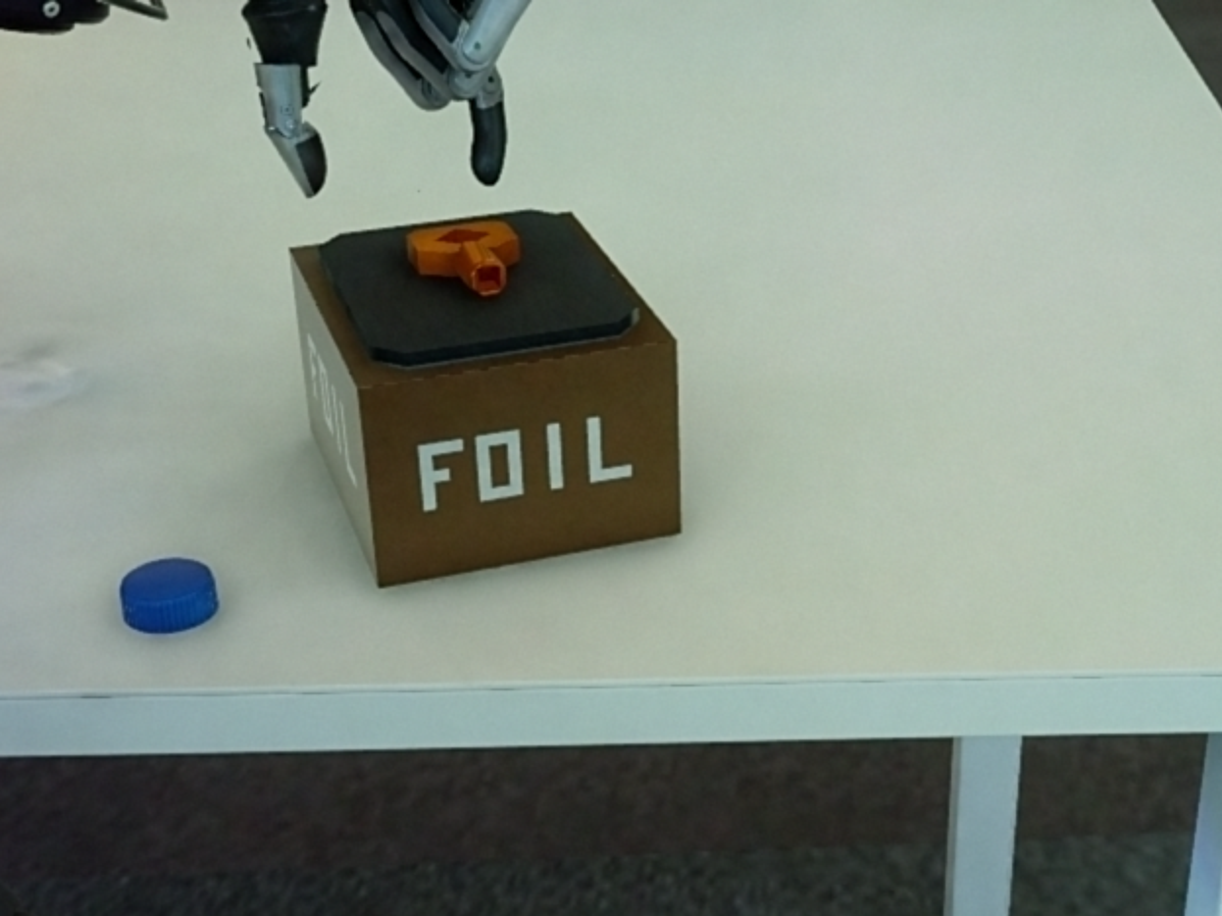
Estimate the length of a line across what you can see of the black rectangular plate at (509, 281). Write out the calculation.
True size ≈ 9.3 cm
Opposite edges: (341, 306), (606, 268)
Size in pixels = sqrt((606 - 341)^2 + (306 - 268)^2) = 268 px
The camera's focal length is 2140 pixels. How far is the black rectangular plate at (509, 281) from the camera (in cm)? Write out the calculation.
Depth = focal length * true size / size in pixels = 2140 * 9.3 / 268 = 74.3 cm
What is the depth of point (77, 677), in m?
0.676
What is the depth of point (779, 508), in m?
0.775
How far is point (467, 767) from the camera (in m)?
1.911
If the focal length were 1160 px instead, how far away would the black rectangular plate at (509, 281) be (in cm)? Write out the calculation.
Depth = focal length * true size / size in pixels = 1160 * 9.3 / 268 = 40.3 cm
